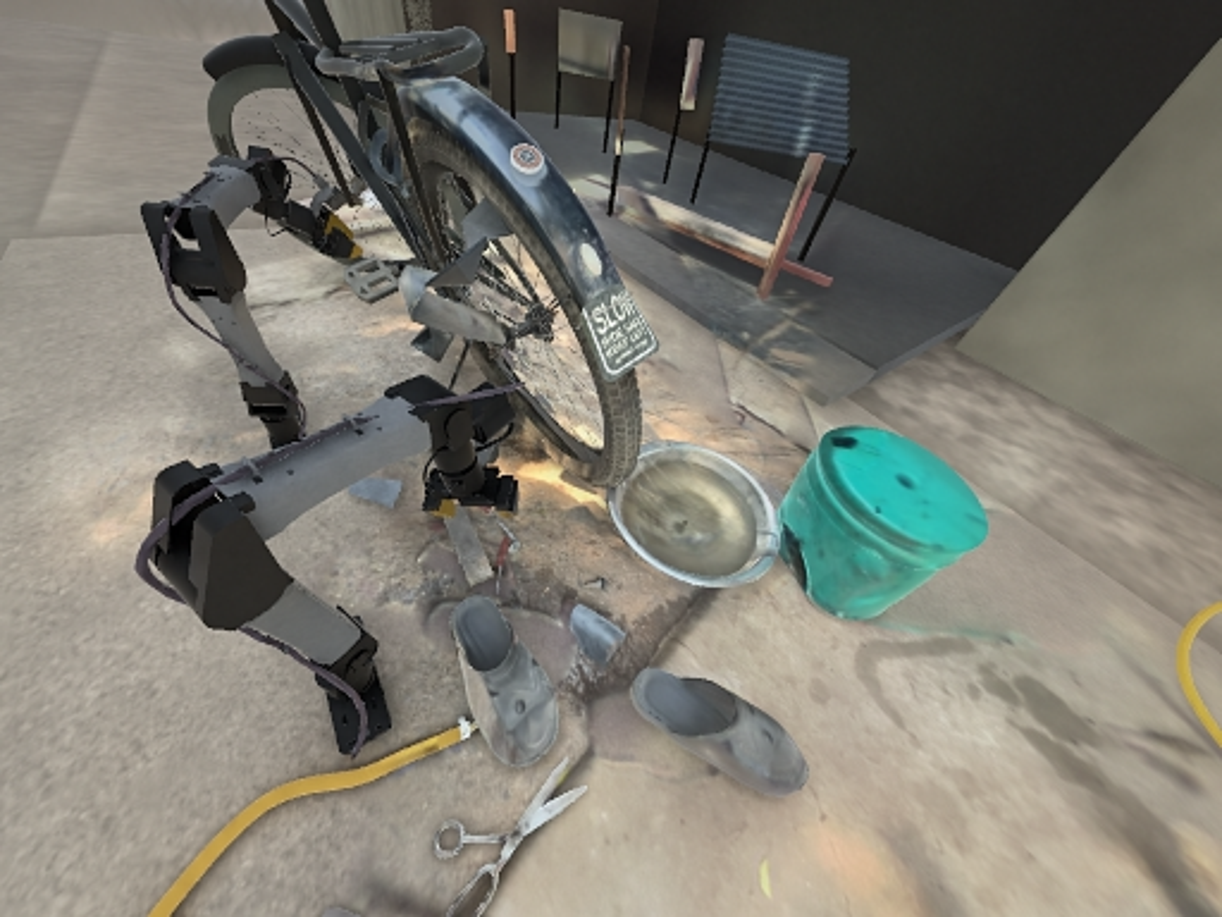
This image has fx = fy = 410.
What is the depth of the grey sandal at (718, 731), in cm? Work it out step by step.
Actual span ~ 10.7 cm
Edges: (702, 759), (740, 697)
Apparent span = sqrt((740 - 702)**2 + (759 - 697)**2) = 73 px
Distance from the camera = focal length * actual span / apparent span = 410 * 10.7 / 73 = 60.1 cm
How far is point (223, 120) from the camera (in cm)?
106.9
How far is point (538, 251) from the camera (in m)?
0.50
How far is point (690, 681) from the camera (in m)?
0.68
